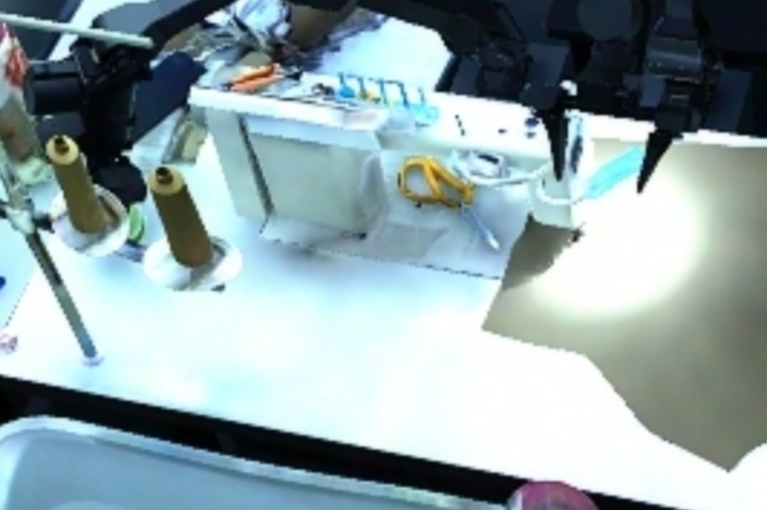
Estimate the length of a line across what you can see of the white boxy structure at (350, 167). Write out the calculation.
True span ≈ 47.8 cm
Opposite edges: (216, 148), (593, 203)
Apparent span = √((593 - 216)² + (203 - 148)²) = 381 px
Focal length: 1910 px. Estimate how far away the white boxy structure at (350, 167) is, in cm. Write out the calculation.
Distance = focal length × true span / apparent span = 1910 × 47.8 / 381 = 239.6 cm
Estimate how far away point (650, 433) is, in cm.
220.2
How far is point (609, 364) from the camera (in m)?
2.264
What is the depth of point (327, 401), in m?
2.290
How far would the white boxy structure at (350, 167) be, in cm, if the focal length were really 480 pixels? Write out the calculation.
Distance = focal length × true span / apparent span = 480 × 47.8 / 381 = 60.2 cm
